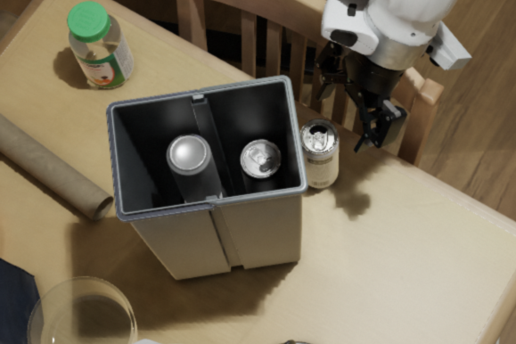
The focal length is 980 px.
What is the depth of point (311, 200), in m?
1.488
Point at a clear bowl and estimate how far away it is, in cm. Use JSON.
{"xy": [101, 324], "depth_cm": 143.2}
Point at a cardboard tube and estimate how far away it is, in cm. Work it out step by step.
Position in the image: (38, 159)
Edges: (40, 181), (58, 156)
Span in pixels = sqrt((58 - 40)**2 + (181 - 156)**2) = 31 px
True span ~ 4.6 cm
Distance = focal length * true span / span in pixels = 980 * 4.6 / 31 = 145.4 cm
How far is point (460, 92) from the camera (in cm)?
238.4
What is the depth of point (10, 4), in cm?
251.8
